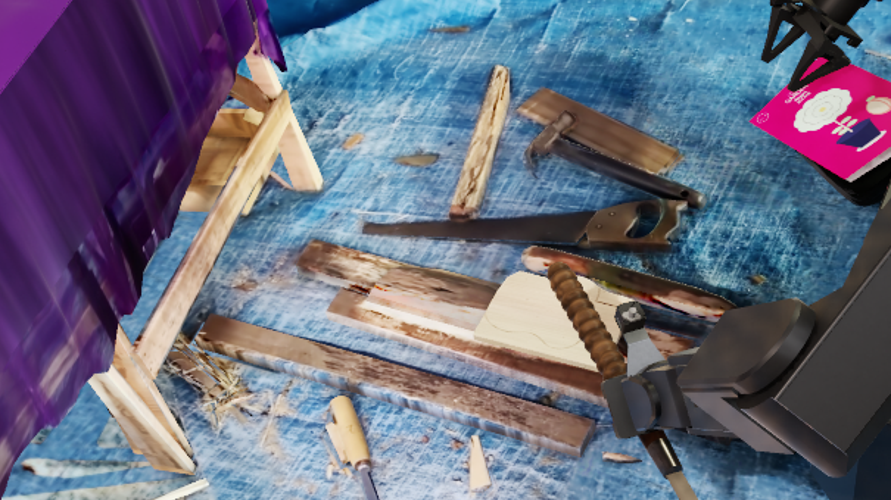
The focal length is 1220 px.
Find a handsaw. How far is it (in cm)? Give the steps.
Location: (617, 233)
Opposite edges: (364, 225), (680, 225)
Size in the image = 680 - 364 = 316 px
True size ≈ 48.6 cm
Depth = focal length * true size / size in the image = 1220 * 48.6 / 316 = 187.6 cm
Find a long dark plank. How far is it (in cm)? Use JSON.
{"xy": [251, 347], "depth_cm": 176.8}
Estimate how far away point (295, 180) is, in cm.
200.1
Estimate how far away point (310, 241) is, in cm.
189.8
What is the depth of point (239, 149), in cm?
211.6
